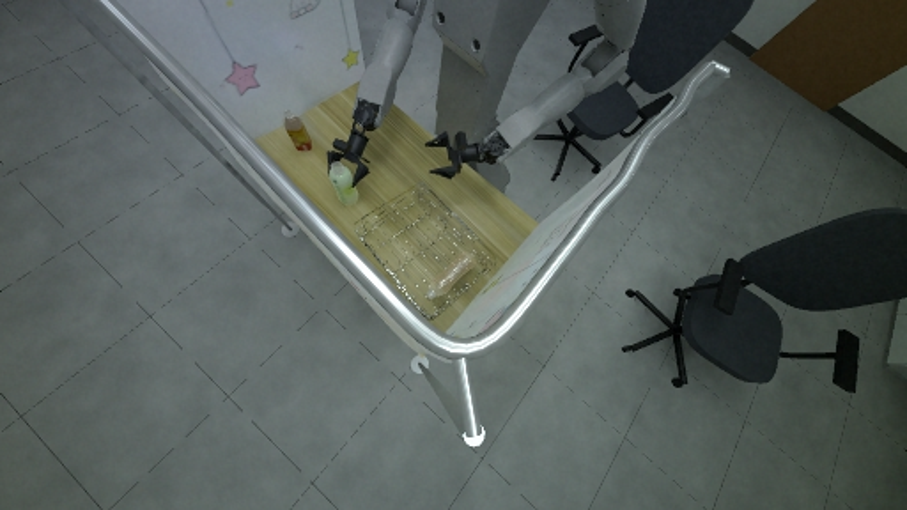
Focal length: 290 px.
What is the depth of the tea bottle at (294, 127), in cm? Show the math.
Physical size: about 15.1 cm
Endpoints: (286, 110), (306, 150)
Size in pixels = sqrt((306 - 286)^2 + (150 - 110)^2) = 45 px
Depth = focal length * physical size / size in pixels = 290 * 15.1 / 45 = 97.3 cm
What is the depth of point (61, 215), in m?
1.606
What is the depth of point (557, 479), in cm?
157.1
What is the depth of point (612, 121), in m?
1.776
